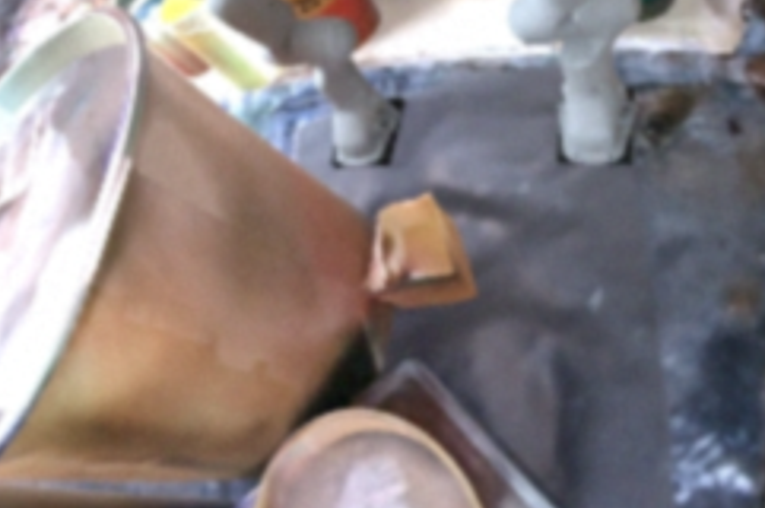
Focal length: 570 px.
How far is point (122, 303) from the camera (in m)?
0.608
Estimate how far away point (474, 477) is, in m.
0.903
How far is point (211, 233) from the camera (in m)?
0.758
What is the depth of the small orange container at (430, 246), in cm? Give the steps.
Real span ≈ 23.3 cm
Opposite edges: (393, 203), (422, 304)
Apparent span = √((422 - 393)² + (304 - 203)²) = 105 px
Distance from the camera = focal length · real span / apparent span = 570 · 23.3 / 105 = 126.5 cm
